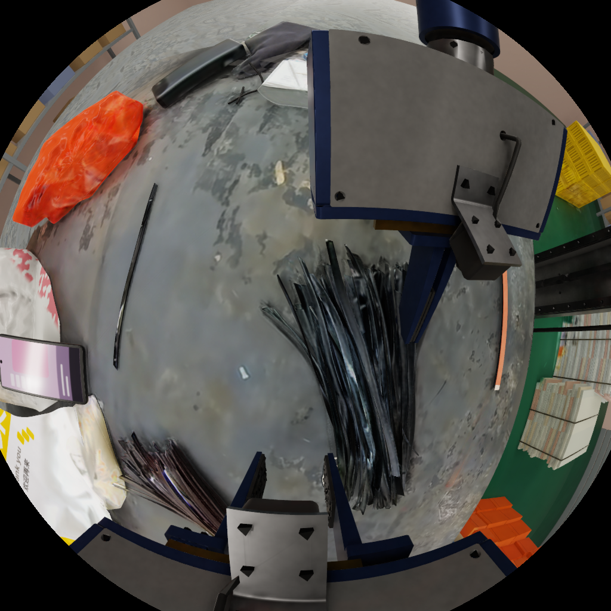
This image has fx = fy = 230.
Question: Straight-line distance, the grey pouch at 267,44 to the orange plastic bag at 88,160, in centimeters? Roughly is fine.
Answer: 31 cm

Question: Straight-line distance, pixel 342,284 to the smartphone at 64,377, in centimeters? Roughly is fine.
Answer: 33 cm

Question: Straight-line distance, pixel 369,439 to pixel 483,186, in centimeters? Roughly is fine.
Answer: 19 cm

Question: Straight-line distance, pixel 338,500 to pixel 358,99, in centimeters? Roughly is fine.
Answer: 18 cm

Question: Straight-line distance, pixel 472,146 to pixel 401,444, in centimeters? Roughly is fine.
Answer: 22 cm

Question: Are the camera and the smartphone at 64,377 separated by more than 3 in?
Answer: yes

